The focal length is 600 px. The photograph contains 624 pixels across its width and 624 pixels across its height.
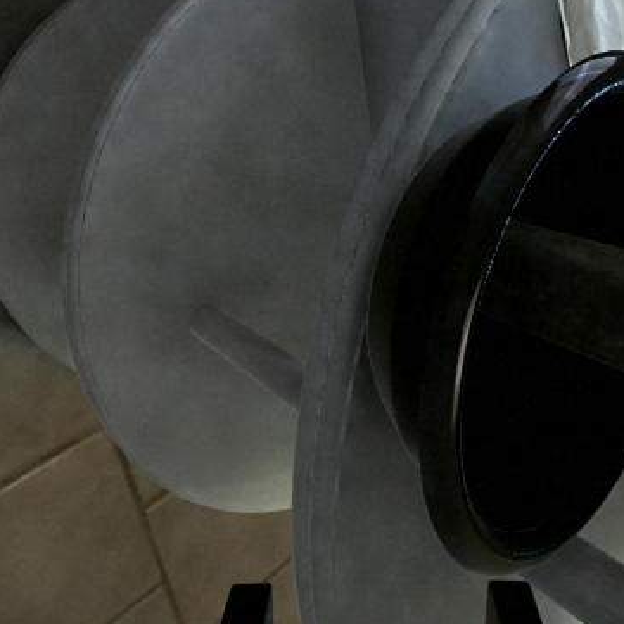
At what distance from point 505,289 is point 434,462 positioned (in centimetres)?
8.2

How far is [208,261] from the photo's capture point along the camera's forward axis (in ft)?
1.58

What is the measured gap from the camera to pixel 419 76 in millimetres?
208

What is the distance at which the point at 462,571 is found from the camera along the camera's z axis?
0.31 meters

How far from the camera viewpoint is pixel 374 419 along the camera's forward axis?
0.23 meters

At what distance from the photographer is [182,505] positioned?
1.03m

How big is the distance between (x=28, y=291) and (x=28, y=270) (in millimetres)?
23

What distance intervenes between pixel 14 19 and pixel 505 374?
640 mm

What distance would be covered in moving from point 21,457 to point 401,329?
0.77m

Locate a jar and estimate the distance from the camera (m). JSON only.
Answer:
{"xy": [550, 267], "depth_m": 0.209}

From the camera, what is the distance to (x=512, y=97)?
0.741 feet

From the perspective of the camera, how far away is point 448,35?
0.21 metres

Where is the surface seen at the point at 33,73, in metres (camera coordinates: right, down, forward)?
(-0.281, -0.245, 0.594)

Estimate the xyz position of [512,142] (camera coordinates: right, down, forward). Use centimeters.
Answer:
(5.3, -4.5, 14.8)

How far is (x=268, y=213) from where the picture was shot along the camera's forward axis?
19.67 inches
